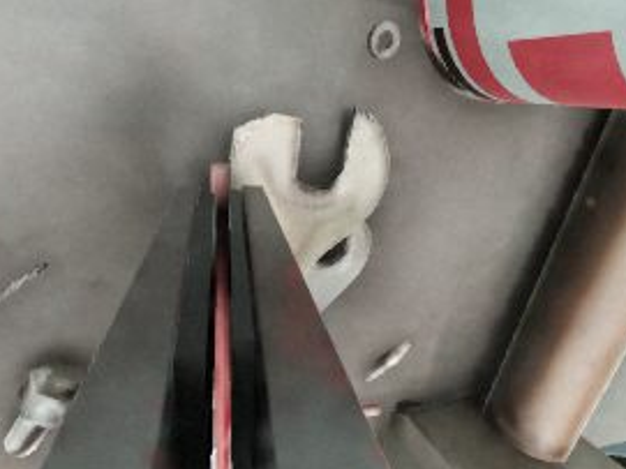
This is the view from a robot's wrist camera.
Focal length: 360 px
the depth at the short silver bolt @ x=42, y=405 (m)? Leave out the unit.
0.084
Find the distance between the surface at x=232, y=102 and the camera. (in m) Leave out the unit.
0.091
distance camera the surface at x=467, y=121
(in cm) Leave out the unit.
13.1
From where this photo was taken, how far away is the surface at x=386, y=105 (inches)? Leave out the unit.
4.5
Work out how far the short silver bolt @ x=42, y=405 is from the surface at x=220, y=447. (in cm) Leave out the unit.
4.7
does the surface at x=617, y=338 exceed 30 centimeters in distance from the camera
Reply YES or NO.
NO.
